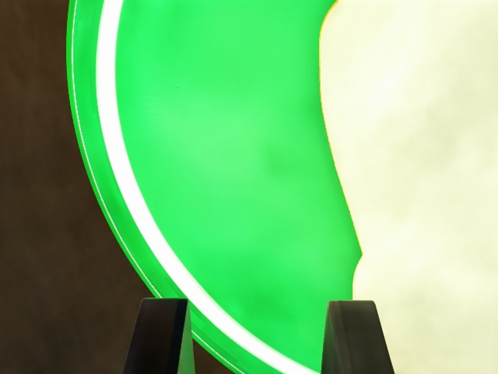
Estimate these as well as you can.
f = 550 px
(1) what correction lines the end effector up with the spot at <485, 110>? horizontal and vertical
Give it in centimeters. Just the number. Count right and up as positive.
Solution: +3.9, +2.9
(2) Is the spot at <473, 373> on the left or right of the gripper as seen in the photo?
Solution: right
(3) the depth at the spot at <255, 161>? Give it in centimeters. Just the number.
Solution: 15.0
(4) Distance from the jaw tips to the spot at <485, 110> along the approach axis? Give it in centimeters. Just the number.
Solution: 2.5
(5) How much does the wrist need to advance for the fingertips to be even with the spot at <473, 373>? Give it in centimeters. Just the number.
Solution: 1.9
(6) How far above or below the gripper's pointing line does the spot at <473, 373> sit in the in-hand camera? Give it in centimeters. Just the number. Positive means up.
Solution: -2.8
